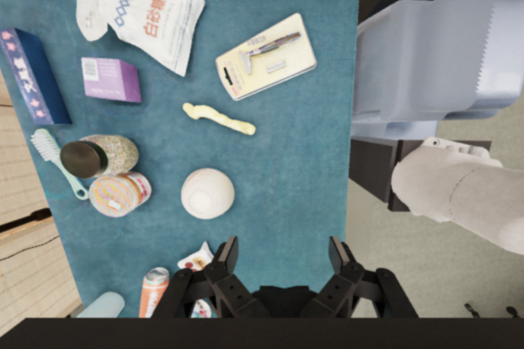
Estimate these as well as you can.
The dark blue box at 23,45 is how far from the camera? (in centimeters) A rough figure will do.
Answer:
That's 35cm.
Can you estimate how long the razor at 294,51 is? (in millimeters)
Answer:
189mm, roughly.
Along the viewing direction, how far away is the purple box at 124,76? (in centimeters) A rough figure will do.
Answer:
36cm, roughly.
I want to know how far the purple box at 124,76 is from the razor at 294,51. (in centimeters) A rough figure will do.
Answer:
About 32cm, straight-line.
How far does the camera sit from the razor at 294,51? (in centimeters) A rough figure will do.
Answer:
Approximately 39cm.
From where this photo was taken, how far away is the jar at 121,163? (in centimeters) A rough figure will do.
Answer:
38cm, roughly.
